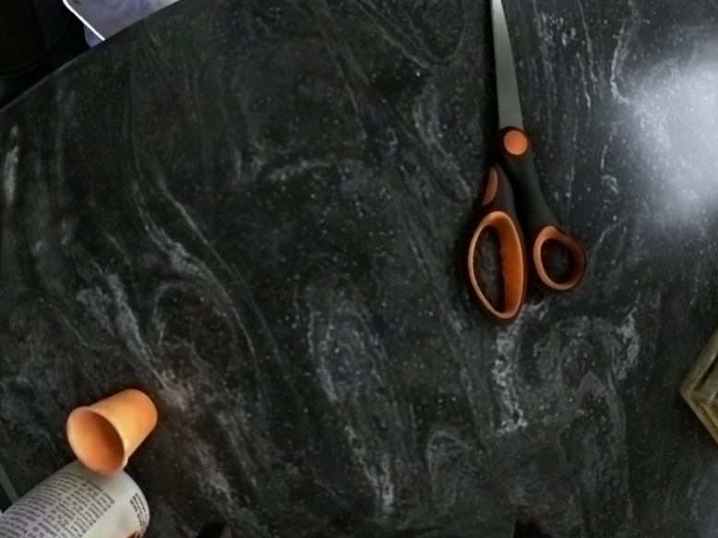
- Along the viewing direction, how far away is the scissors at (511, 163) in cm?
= 22.9
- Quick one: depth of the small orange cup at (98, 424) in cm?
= 22.4
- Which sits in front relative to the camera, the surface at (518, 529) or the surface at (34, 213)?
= surface at (518, 529)
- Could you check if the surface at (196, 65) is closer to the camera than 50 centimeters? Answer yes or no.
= Yes
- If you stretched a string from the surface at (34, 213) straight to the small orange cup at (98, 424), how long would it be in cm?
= 14.8
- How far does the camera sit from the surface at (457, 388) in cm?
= 24.6
